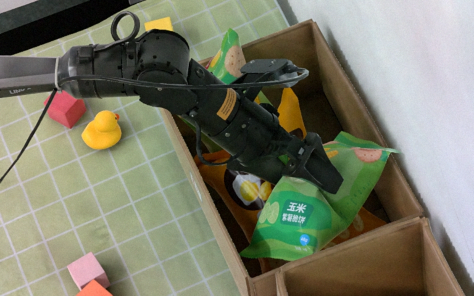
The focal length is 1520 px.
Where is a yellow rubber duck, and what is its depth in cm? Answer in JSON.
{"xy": [103, 126], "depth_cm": 193.0}
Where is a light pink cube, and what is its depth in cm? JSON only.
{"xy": [81, 272], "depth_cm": 181.9}
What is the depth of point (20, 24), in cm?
302.4
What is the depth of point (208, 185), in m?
1.894
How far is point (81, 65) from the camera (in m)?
1.593
